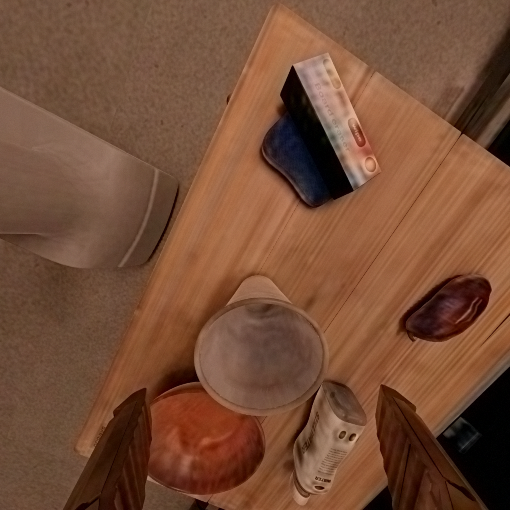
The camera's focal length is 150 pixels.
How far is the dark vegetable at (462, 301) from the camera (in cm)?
20.6
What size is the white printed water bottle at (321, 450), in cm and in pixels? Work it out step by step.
True span ~ 20.6 cm
Endpoints: (302, 495), (350, 389)
Span in pixels = sqrt((350 - 302)**2 + (495 - 389)**2) = 116 px
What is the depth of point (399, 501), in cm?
6.7
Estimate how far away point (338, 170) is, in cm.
17.8
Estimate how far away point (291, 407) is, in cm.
12.7
